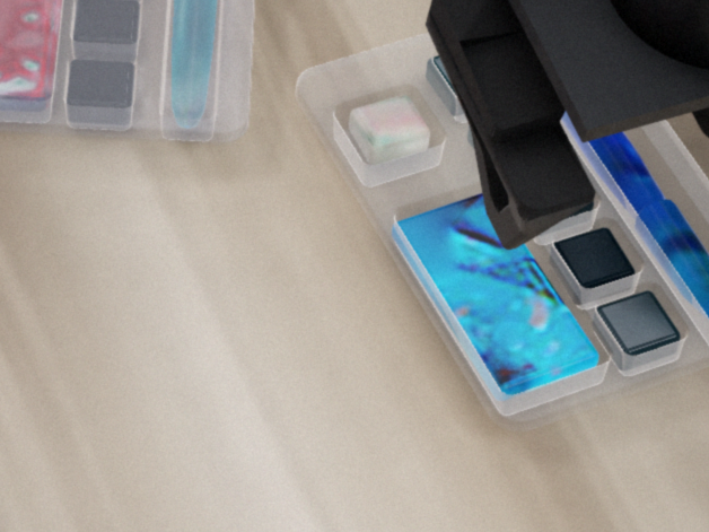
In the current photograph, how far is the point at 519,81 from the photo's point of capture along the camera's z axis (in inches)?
29.21

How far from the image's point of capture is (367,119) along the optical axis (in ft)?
2.975

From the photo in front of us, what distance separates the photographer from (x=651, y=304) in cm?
86.6

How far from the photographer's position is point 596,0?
73.0cm

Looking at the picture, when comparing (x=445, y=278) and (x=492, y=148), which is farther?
(x=445, y=278)

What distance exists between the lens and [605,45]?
2.374 ft

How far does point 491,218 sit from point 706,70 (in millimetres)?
105

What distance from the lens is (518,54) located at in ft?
2.448

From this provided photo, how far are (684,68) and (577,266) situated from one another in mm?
159

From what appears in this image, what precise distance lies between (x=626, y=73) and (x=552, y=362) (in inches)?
6.06

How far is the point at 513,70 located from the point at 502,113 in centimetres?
1.4

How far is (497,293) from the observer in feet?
2.849

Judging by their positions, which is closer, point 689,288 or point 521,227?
point 521,227

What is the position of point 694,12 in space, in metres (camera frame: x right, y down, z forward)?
(0.084, -0.062, 0.707)

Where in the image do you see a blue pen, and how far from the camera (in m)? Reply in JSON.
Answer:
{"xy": [672, 232], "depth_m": 0.879}

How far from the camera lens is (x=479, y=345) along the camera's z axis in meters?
0.855

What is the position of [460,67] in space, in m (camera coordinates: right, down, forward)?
(0.027, -0.052, 0.746)

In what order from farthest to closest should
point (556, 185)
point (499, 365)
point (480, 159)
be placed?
point (499, 365) → point (480, 159) → point (556, 185)
